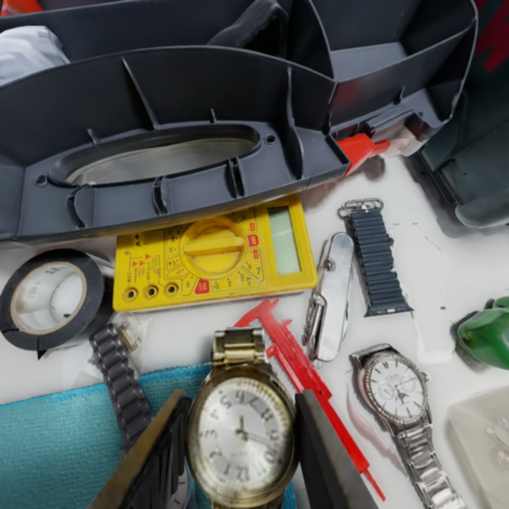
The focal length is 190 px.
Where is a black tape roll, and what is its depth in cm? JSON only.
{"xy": [27, 326], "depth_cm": 11.4}
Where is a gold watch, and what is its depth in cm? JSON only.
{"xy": [262, 437], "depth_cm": 6.6}
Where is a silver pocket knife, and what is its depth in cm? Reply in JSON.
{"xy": [335, 256], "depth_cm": 13.6}
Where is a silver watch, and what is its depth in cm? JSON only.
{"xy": [410, 413], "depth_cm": 10.9}
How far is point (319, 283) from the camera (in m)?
0.133
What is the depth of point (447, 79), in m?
0.115
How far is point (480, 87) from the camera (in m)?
0.115
